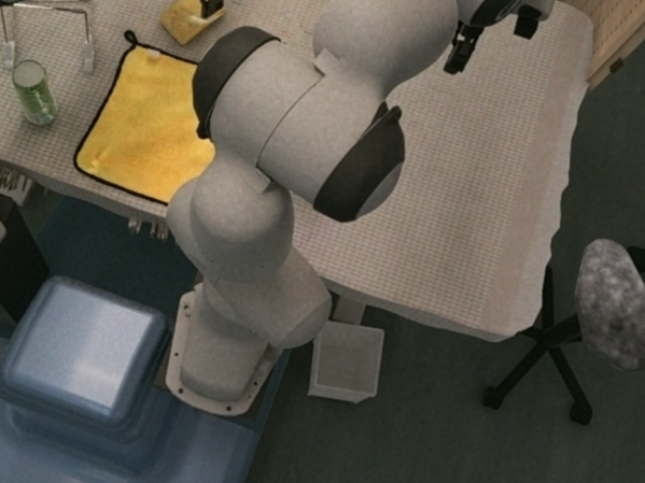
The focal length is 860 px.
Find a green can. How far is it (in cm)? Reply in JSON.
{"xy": [40, 95], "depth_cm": 141.7}
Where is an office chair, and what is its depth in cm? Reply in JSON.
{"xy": [639, 338], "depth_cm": 175.4}
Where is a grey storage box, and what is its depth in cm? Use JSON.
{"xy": [346, 368], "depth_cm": 213.3}
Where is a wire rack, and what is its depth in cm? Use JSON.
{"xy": [9, 47], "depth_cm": 152.6}
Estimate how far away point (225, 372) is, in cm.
128.3
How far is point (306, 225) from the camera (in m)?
1.485
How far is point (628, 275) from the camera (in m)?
1.805
